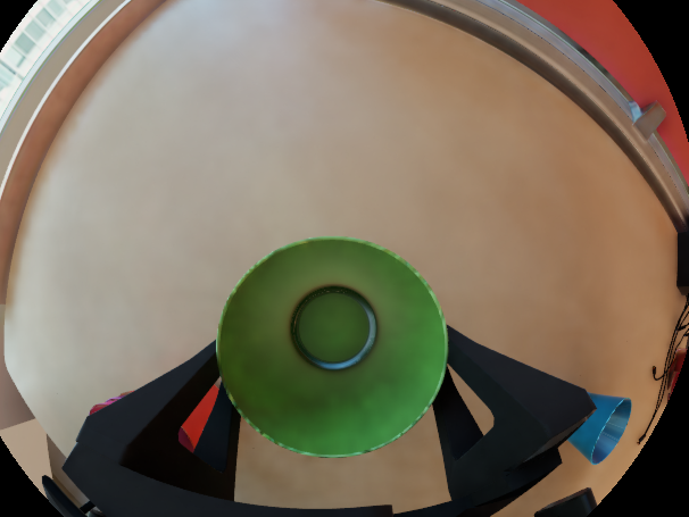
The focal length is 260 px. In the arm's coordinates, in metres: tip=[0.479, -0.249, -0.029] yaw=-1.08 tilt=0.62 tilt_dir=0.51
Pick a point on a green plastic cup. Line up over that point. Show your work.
Green plastic cup: at (300, 347)
Where the gripper would land: (332, 316)
Error right in the image: about -0.022 m
Error up in the image: about -0.019 m
Image right, in the arm's axes = (cos(yaw), sin(yaw)) = (cos(-1.08), sin(-1.08)) = (0.471, -0.882)
Image up, in the arm's axes = (-sin(yaw), cos(yaw)) = (0.882, 0.471)
Move = error right * image right + error up * image up = -0.022 * (0.471, -0.882) + (-0.019) * (0.882, 0.471) = (-0.027, 0.010) m
Goal = tip + move = (0.479, -0.249) + (-0.027, 0.010) = (0.452, -0.239) m
Length of the move = sqrt((-0.027)^2 + 0.010^2) = 0.029 m
Lined up already (within 0.02 m)? 0.029 >= 0.02, so no
